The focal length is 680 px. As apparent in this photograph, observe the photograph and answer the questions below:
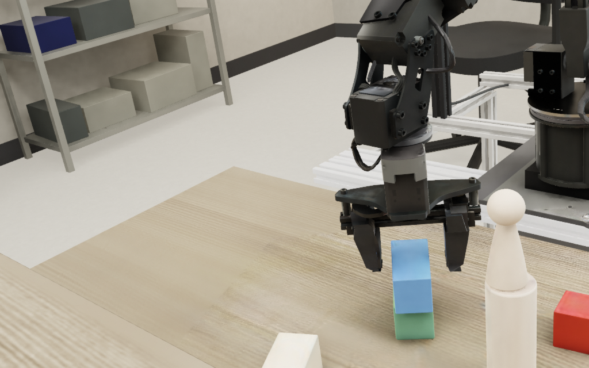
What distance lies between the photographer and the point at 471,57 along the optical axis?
6.967 ft

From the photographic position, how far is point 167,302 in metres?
0.602

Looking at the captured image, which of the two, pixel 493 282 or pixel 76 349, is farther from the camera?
pixel 493 282

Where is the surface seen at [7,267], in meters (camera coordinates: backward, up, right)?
(-0.412, -0.051, -0.175)

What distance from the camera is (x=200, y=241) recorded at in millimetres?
700

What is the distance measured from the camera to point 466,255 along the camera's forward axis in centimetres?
60.5

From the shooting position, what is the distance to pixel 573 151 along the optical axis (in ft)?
2.094

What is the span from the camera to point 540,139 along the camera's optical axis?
25.82 inches

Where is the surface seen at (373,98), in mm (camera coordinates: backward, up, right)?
(-424, 54, 50)

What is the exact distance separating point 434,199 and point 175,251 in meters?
0.321

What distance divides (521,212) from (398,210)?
0.305 feet

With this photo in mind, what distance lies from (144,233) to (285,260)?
18.2 centimetres

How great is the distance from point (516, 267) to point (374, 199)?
4.56 inches

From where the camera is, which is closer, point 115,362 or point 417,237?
point 115,362

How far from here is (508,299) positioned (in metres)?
0.390

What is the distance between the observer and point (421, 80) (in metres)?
0.430

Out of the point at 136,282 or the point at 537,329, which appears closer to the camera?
the point at 537,329

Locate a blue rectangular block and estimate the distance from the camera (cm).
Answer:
[418, 300], 48.1 cm
